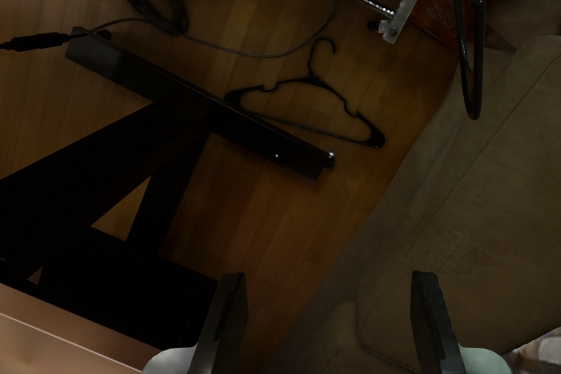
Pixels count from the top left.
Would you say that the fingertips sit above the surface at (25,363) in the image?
Yes.
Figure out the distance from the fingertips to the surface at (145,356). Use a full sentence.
The gap between the jaw tips and the surface at (145,356) is about 28.4 cm.
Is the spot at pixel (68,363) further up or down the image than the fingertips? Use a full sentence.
The spot at pixel (68,363) is further down in the image.
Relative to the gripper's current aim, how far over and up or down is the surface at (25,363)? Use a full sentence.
The horizontal and vertical correction to target the surface at (25,363) is 25.3 cm left and 20.0 cm down.
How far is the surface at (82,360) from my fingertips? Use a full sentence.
The gap from the gripper tips to the surface at (82,360) is around 30.4 cm.
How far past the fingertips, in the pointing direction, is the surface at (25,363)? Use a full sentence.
In the gripper's forward direction, the gap from the tips to the surface at (25,363) measures 12.2 cm.
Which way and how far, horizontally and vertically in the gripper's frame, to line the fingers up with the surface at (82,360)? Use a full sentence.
Aligning the claw with the surface at (82,360) in the tool frame takes 20.3 cm left and 19.2 cm down.
